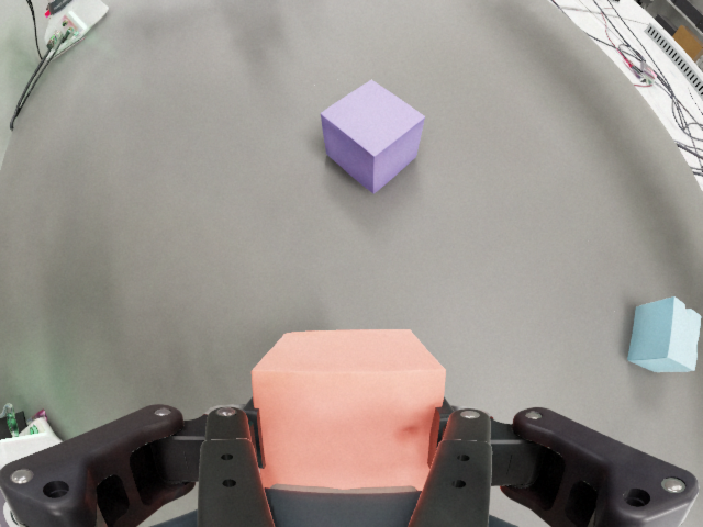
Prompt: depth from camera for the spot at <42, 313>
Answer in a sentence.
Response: The spot at <42, 313> sits about 25.8 centimeters away.

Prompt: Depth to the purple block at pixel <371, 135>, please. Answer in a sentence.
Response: The purple block at pixel <371, 135> sits about 22.9 centimeters away.

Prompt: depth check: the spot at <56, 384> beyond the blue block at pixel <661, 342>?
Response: Yes.

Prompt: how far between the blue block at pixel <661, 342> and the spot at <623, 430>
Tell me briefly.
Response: Estimated: 10.2 centimeters.

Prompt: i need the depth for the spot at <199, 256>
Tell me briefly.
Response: Approximately 26.9 centimeters.

